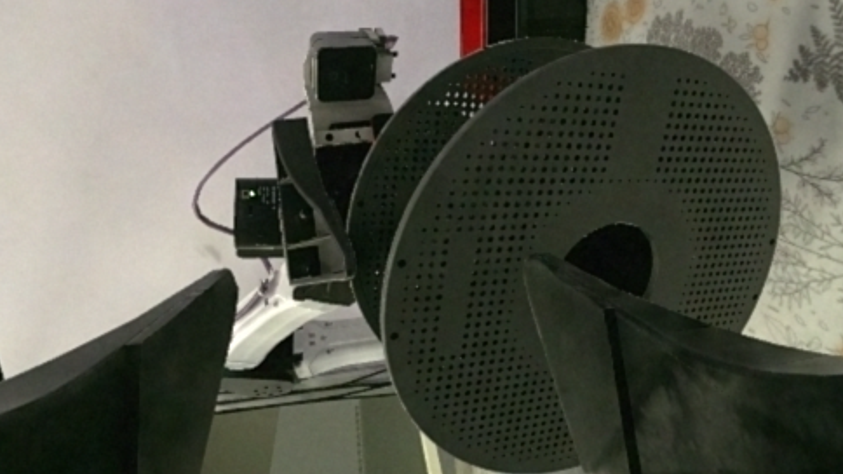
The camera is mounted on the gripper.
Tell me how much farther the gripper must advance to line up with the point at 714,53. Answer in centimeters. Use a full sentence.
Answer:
Measured along the approach axis, the fingertips are short of the point at 714,53 by 21.0 cm.
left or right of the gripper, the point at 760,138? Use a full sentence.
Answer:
To bring the tool in line with the point at 760,138, nudge it right.
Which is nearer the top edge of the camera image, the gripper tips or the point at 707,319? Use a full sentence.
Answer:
The gripper tips are closer to the top edge than the point at 707,319.
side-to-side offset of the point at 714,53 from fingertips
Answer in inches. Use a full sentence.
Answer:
The arm's lateral step to align the jaws with the point at 714,53 is 9.4 in to the right.
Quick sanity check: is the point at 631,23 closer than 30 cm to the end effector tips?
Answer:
No
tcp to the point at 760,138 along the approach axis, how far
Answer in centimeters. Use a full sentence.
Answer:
Counting only the direction the gripper points, the point at 760,138 is ahead of the jaw tips by 7.3 cm.
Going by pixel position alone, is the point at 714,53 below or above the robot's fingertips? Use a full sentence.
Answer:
The point at 714,53 appears above the robot's fingertips in the photo.
